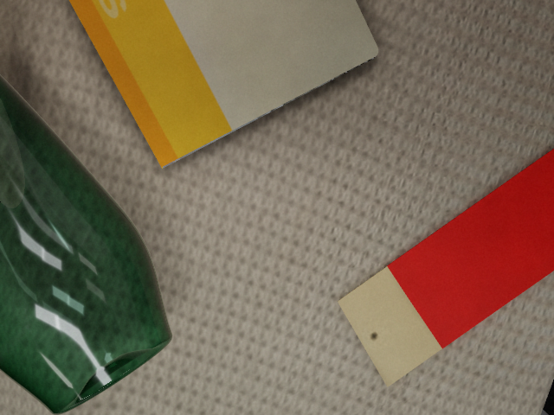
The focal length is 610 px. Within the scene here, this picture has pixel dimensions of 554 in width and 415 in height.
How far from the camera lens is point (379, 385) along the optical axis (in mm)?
403

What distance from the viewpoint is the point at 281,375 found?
0.40 m

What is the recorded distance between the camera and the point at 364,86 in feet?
1.22

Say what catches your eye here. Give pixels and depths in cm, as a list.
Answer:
- red strip (399, 328): 39.6 cm

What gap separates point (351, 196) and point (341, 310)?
74mm

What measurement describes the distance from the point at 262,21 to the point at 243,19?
11 millimetres

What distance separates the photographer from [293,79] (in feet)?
1.18

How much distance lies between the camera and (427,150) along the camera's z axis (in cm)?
38.2

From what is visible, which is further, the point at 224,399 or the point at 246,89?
the point at 224,399

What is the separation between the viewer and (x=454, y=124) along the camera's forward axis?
38.1 cm

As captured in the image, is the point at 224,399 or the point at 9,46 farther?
the point at 224,399

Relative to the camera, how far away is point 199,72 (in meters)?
0.35

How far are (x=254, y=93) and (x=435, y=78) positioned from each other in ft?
0.37

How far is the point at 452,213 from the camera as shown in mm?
390

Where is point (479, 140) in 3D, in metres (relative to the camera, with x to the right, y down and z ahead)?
(0.127, -0.042, 0.384)

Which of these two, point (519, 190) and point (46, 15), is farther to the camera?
point (519, 190)

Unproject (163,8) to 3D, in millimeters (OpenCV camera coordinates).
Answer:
(-65, -114, 347)

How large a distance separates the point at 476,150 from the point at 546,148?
0.05 m
